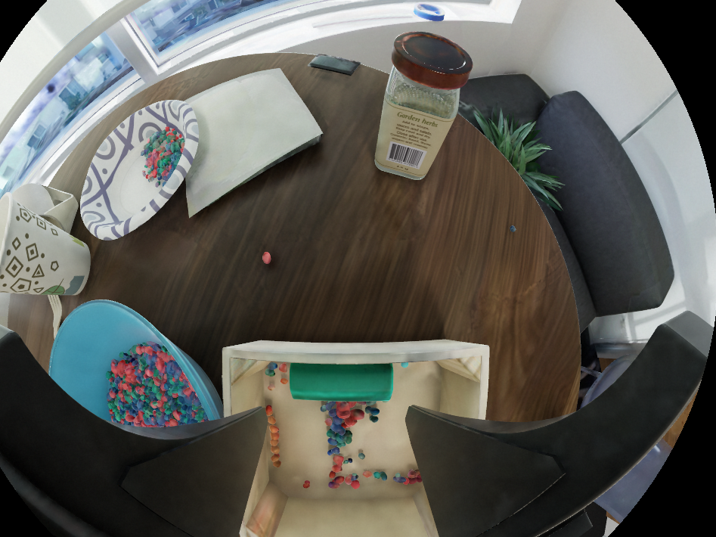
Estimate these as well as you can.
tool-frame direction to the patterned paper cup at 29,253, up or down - up
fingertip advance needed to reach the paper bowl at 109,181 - 0.147 meters
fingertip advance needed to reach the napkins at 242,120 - 0.165 meters
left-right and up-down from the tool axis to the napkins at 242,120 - left 0.083 meters, then up 0.152 meters
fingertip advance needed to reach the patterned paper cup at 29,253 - 0.034 meters
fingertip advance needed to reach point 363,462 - 0.014 meters
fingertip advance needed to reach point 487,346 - 0.012 meters
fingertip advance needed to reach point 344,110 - 0.176 meters
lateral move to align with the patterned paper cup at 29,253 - left 0.250 meters
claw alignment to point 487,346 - right 0.074 meters, then up 0.027 meters
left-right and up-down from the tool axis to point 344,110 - right 0.009 meters, then up 0.159 meters
